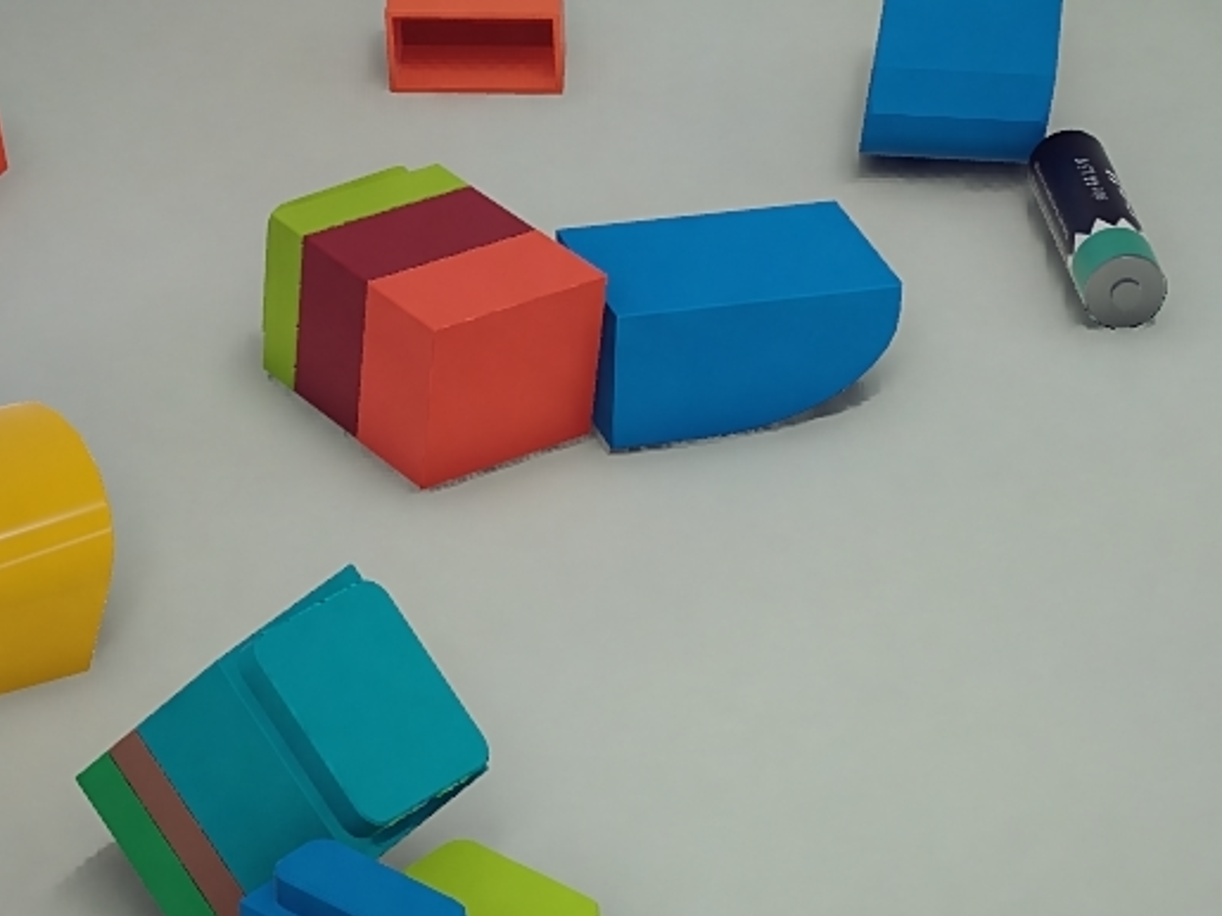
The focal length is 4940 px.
Question: Looking at this picture, how long is the red block at column 475, row 328 in m? Use a full sentence.
Answer: The overall length of the red block at column 475, row 328 works out to 0.061m.

Question: Judging by the image, how wide do you think the red block at column 475, row 328 is in m? Use a full sentence.
Answer: The estimated width of the red block at column 475, row 328 is 0.044m.

Question: camera to the blue block at column 696, row 297 distance pls
(Unit: m) Use a full sentence.
Answer: The distance between the camera and the blue block at column 696, row 297 comes out to 0.780m.

Question: I'd like the distance from the camera to the red block at column 475, row 328. (Unit: m) Use a full sentence.
Answer: The distance between the lens and the red block at column 475, row 328 is 0.759m.

